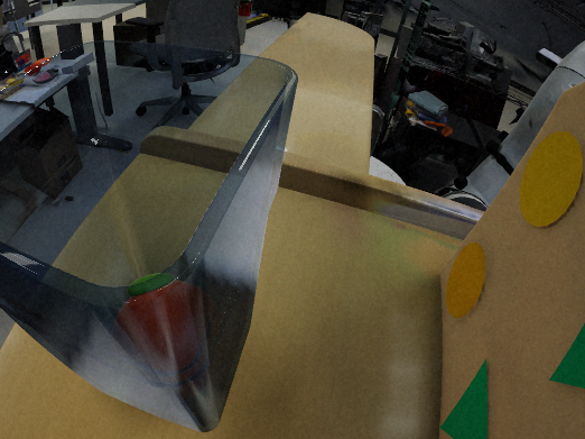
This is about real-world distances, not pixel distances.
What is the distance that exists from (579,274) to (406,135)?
1.681 metres

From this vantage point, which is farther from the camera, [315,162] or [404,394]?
[315,162]

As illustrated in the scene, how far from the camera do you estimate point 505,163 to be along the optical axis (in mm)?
421

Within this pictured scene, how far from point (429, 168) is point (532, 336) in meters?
1.797

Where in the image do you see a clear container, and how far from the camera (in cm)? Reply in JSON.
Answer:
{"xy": [149, 181], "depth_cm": 9.5}

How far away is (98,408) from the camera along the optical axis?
3.94 inches

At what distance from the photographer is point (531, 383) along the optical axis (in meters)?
0.070

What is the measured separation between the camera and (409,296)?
16.0 cm

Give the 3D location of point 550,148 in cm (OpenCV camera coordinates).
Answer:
(8.9, -2.5, 9.1)

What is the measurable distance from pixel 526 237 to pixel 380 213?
105 mm

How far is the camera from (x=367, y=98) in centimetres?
36.1

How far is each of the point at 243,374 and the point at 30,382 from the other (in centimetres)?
9.3

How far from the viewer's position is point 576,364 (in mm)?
56

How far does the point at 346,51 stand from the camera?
1.575 ft

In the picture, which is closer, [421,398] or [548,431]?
[548,431]

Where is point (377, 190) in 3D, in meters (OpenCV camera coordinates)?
(0.048, -0.017, 0.186)

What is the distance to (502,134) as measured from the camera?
0.432 metres

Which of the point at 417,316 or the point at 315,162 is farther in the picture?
the point at 315,162
